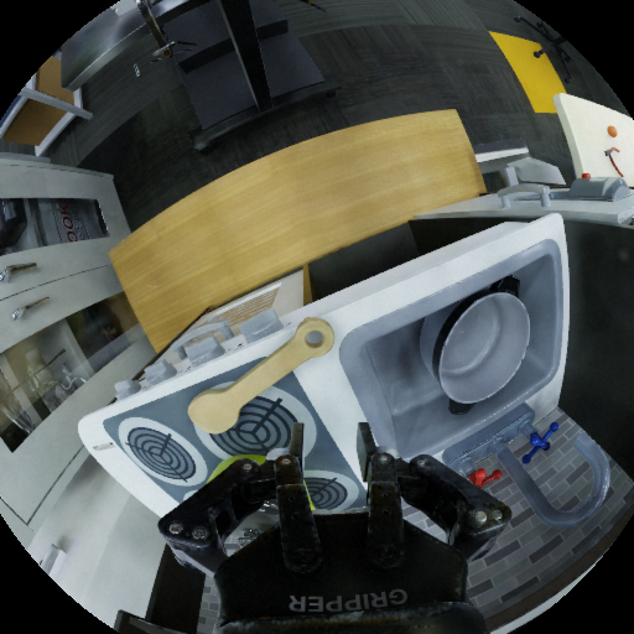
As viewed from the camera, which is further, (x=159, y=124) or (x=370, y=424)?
(x=159, y=124)

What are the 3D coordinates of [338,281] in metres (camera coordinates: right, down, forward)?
(0.054, -0.088, 0.635)

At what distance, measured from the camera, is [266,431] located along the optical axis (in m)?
0.22

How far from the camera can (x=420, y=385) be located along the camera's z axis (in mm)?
292

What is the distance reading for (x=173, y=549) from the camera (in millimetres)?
56

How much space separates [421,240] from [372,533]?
0.62 m

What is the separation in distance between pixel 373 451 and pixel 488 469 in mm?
267

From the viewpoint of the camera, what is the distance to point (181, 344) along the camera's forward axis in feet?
1.02

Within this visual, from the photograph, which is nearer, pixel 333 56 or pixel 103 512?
pixel 103 512

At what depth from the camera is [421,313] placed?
185mm

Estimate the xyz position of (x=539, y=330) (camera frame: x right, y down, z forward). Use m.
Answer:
(0.270, 0.016, 0.230)

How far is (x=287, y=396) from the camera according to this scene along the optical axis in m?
0.20

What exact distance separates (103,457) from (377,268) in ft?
2.24

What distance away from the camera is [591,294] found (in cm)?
15.7

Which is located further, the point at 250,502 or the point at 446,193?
the point at 446,193

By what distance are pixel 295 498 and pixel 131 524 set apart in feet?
1.98

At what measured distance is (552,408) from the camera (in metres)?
0.25
